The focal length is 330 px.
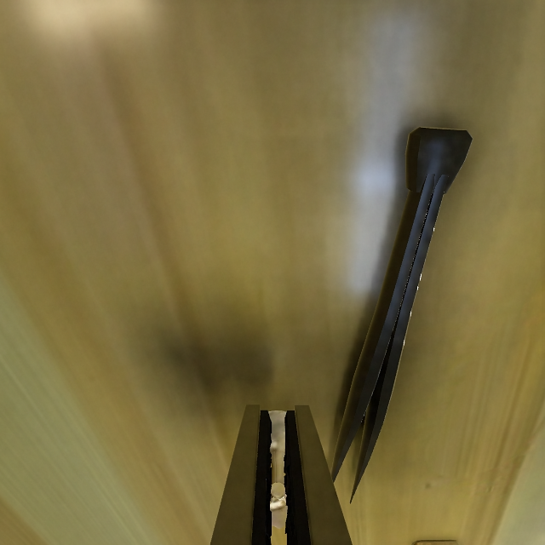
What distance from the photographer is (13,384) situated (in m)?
0.11

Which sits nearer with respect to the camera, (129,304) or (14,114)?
(14,114)

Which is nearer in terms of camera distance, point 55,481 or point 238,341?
point 238,341

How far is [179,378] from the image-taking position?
10.8 centimetres

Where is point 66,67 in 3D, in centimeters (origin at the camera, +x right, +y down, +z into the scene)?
(-4.1, -4.1, 6.7)

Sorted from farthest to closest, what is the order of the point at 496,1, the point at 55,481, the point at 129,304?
the point at 55,481 > the point at 129,304 > the point at 496,1

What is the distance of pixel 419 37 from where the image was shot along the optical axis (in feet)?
0.22

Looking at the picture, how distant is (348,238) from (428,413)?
0.253 feet

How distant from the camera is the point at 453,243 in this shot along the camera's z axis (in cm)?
8.8

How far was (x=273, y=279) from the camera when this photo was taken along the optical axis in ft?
0.30

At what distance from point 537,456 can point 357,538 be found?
90 mm

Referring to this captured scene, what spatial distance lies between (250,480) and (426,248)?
6.3 centimetres

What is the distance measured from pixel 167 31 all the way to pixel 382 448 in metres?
0.14

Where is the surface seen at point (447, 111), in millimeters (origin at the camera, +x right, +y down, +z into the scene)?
(38, -35, 73)

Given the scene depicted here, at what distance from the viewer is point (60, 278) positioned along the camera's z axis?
0.09 m

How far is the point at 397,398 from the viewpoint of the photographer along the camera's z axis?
0.12 m

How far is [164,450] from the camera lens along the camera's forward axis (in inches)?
4.91

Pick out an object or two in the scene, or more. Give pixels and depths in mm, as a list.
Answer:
- black tweezers (370, 380): 99 mm
